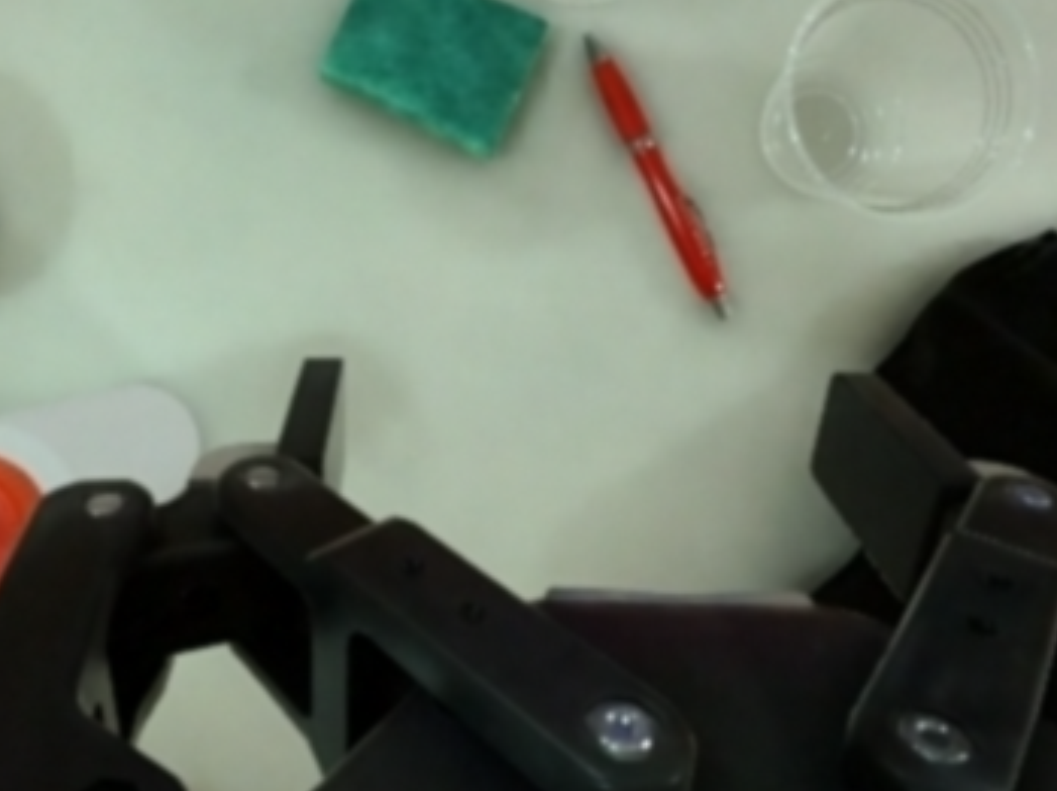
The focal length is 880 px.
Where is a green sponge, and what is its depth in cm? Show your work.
Pixel: (449, 53)
Edge pixels: (348, 9), (522, 90)
Size in the image = √((522 − 348)² + (90 − 9)²) = 192 px
True size ≈ 7.9 cm
Depth = focal length × true size / size in the image = 880 × 7.9 / 192 = 36.2 cm
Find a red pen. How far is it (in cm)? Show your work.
Pixel: (707, 265)
Edge pixels: (588, 30), (729, 313)
Size in the image = √((729 − 588)² + (313 − 30)²) = 316 px
True size ≈ 13.6 cm
Depth = focal length × true size / size in the image = 880 × 13.6 / 316 = 37.9 cm
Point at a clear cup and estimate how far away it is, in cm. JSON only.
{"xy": [931, 101], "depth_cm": 36.4}
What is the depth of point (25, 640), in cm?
8.5
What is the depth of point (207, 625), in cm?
11.2
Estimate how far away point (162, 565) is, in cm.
10.6
